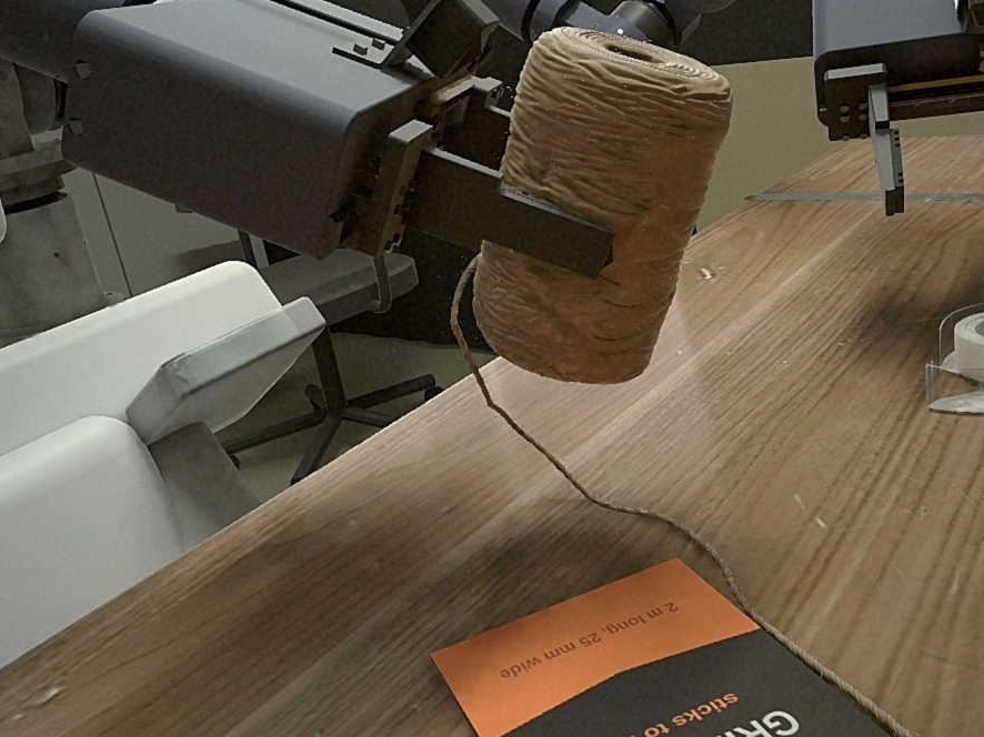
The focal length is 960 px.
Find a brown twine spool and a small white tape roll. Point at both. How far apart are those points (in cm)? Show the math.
Brown twine spool: pixel (632, 162), depth: about 28.8 cm
Small white tape roll: pixel (976, 345), depth: about 41.5 cm
Difference in the image plane: about 17.5 cm
Depth difference = 41.5 - 28.8 = 12.7 cm
Straight-line distance = sqrt(difference in the image plane^2 + depth difference^2) = sqrt(17.5^2 + 12.7^2) = 21.6 cm
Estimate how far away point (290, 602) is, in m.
0.35
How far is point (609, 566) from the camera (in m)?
0.34
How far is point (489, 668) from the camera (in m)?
0.29
